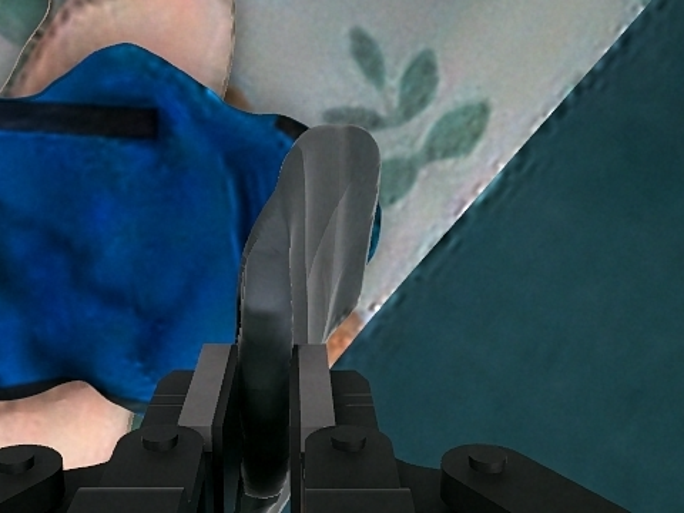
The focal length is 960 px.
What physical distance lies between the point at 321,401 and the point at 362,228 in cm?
13.6

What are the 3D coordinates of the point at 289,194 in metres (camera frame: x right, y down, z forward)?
(-0.010, -0.012, 0.179)

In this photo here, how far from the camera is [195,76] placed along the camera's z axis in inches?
12.48

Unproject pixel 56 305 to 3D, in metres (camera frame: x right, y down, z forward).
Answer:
(-0.095, 0.016, 0.316)

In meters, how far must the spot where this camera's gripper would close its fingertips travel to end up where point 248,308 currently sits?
0.020

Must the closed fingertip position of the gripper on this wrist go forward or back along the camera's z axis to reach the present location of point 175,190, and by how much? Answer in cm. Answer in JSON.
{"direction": "forward", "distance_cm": 14.2}

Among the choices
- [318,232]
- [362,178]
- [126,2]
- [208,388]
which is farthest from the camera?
[126,2]

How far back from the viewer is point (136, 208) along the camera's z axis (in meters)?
0.309

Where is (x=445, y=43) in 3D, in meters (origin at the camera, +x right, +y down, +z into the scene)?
(0.035, -0.072, 0.325)

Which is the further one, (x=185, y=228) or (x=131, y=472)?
(x=185, y=228)

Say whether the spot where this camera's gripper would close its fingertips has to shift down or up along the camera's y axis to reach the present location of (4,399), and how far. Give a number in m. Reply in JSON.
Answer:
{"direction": "down", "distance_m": 0.022}

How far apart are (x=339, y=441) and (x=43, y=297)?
8.29 inches

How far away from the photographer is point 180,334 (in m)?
0.323

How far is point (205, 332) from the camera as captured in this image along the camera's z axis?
325 millimetres

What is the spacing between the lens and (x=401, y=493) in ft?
0.357

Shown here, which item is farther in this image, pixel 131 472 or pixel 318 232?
pixel 318 232

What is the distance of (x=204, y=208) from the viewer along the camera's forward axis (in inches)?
12.38

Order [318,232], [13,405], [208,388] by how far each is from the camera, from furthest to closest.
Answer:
[13,405] → [318,232] → [208,388]

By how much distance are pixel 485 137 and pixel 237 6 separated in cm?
9.5

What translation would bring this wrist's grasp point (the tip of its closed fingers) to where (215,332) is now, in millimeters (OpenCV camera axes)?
(-29, -1, 156)

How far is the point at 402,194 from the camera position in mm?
335

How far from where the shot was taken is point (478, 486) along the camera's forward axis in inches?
4.76

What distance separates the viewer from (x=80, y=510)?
0.104 m

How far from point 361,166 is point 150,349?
11.2 cm

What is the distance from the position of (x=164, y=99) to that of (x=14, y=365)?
0.104 m

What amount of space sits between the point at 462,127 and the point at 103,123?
0.120 m

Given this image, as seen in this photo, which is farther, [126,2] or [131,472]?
[126,2]
